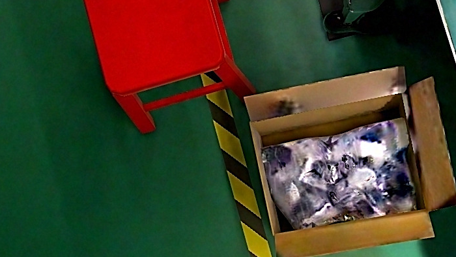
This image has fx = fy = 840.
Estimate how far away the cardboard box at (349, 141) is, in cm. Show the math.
Actual size: about 41.5 cm
Edges: (337, 78), (371, 247)
Size in the image = sqrt((371 - 337)^2 + (247 - 78)^2) = 172 px
Depth = focal length * actual size / size in the image = 840 * 41.5 / 172 = 202.7 cm
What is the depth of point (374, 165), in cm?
222.2
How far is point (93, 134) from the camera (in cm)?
236.0
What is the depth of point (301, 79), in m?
2.34
